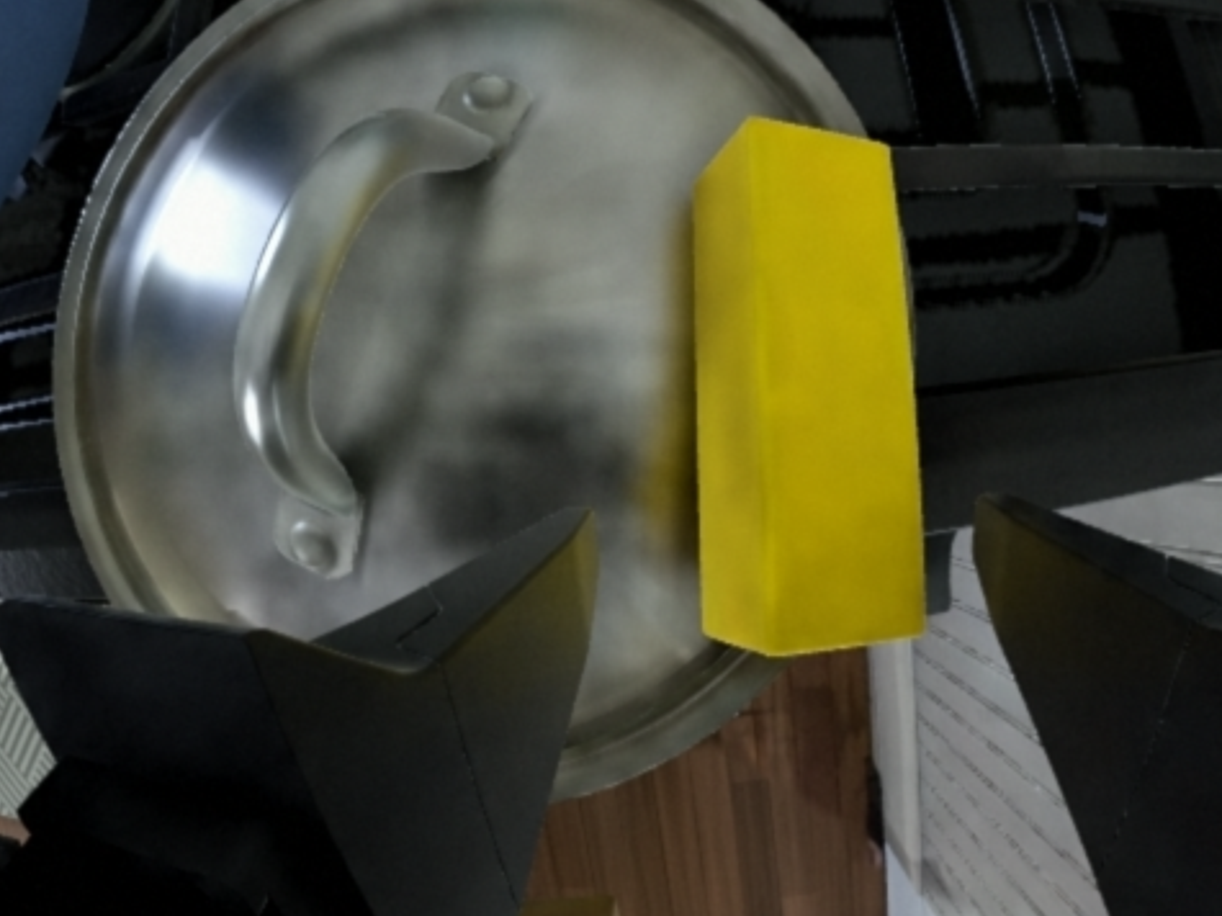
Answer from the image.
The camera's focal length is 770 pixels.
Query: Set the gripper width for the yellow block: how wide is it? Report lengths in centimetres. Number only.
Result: 3.6
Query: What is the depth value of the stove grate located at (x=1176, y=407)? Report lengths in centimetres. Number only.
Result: 15.4
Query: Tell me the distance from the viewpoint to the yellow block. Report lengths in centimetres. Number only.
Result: 10.6
